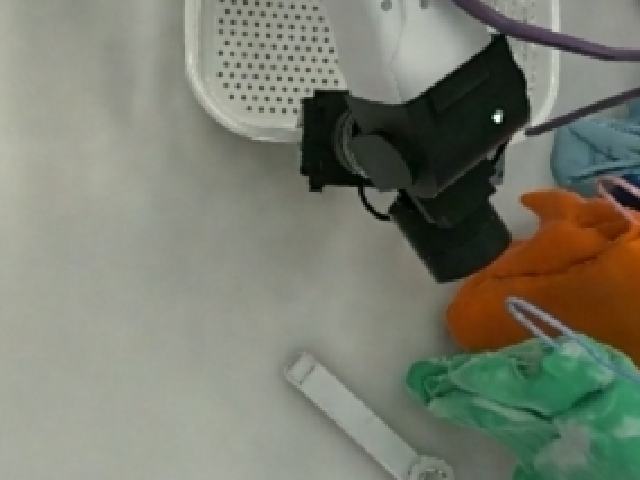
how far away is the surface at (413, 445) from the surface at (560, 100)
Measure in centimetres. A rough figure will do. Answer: 40
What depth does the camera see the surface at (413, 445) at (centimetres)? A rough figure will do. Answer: 75
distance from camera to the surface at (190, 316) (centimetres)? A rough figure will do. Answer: 67
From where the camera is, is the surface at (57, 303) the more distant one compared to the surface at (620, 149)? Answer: Nope.
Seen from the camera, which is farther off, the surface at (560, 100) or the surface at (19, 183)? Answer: surface at (560, 100)
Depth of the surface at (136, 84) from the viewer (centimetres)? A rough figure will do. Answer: 64
